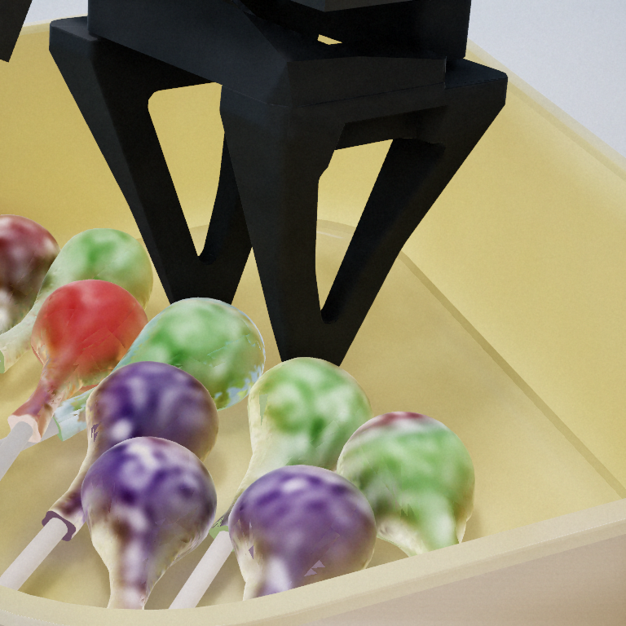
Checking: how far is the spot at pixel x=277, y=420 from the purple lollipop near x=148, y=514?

roughly 40mm

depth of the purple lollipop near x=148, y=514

roughly 337mm

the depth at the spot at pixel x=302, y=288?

roughly 380mm

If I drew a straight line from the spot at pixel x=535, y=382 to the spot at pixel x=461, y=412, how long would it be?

roughly 18mm

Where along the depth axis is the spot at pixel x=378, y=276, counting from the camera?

roughly 396mm

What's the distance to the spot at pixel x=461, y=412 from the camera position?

roughly 397mm

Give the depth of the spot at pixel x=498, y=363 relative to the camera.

roughly 408mm

